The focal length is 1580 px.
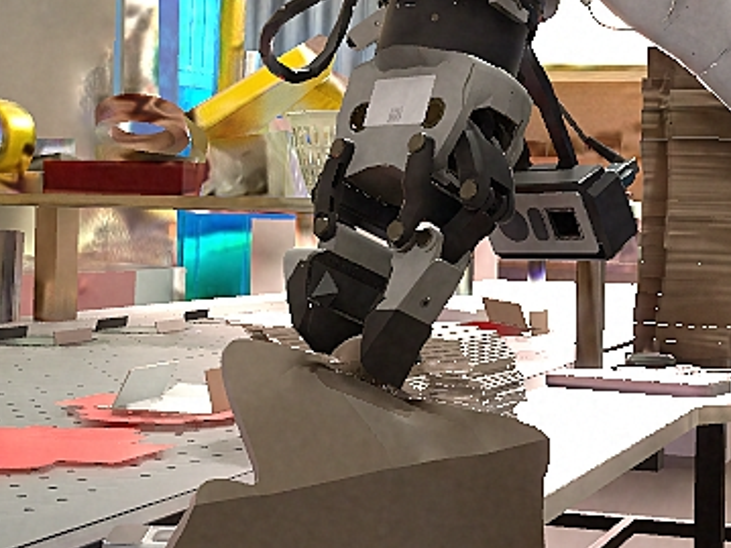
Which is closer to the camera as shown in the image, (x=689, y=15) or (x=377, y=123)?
(x=377, y=123)

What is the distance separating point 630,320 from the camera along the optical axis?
2536 millimetres

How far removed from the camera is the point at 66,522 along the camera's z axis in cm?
77.8

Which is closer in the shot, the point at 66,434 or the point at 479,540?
the point at 479,540

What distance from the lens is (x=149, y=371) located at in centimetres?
124.8

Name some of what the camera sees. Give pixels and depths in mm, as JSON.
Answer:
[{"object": "folded insert", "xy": [212, 400], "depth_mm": 1195}]

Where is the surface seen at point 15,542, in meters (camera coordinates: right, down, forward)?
(-0.161, 0.123, 0.728)

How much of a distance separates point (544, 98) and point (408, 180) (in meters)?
0.113

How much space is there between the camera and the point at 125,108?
197.8 cm

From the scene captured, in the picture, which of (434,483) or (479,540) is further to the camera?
(479,540)

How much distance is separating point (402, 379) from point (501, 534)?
3.60 inches

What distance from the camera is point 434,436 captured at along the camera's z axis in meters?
0.600

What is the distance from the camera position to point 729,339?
1643 mm

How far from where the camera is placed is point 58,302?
7.320 ft

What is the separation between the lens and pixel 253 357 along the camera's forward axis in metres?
0.550

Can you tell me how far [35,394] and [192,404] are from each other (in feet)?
0.588

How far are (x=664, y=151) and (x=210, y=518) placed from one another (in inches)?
50.55

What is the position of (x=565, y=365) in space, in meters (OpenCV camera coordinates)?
(0.212, 0.097, 1.676)
